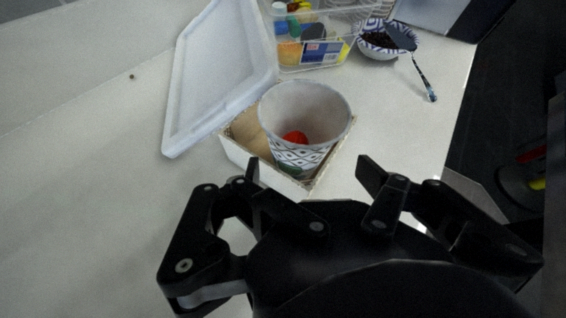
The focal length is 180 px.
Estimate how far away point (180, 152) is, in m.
0.254
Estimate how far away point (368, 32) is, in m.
0.454
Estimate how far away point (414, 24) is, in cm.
50.2
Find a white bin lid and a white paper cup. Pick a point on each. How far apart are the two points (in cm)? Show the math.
White bin lid: at (223, 81), depth ≈ 24.4 cm
White paper cup: at (318, 124), depth ≈ 22.6 cm
Difference in the image plane ≈ 13.9 cm
Depth difference = 24.4 − 22.6 = 1.8 cm
Distance = √(difference in the image plane² + depth difference²) = √(13.9² + 1.8²) = 14.0 cm
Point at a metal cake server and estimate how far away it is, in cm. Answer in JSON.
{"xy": [408, 43], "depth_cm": 38.3}
